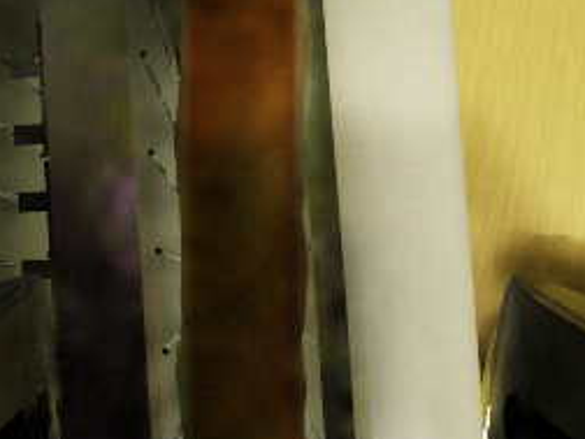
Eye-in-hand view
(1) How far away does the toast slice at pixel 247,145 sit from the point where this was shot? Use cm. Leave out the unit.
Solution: 10.5
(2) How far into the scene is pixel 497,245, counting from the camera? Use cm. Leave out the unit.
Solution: 30.7
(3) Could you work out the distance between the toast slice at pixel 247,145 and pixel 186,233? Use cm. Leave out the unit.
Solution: 1.4
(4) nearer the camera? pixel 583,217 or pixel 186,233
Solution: pixel 186,233
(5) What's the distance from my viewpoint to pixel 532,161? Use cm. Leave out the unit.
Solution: 31.0
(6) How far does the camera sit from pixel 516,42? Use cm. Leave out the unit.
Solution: 31.2
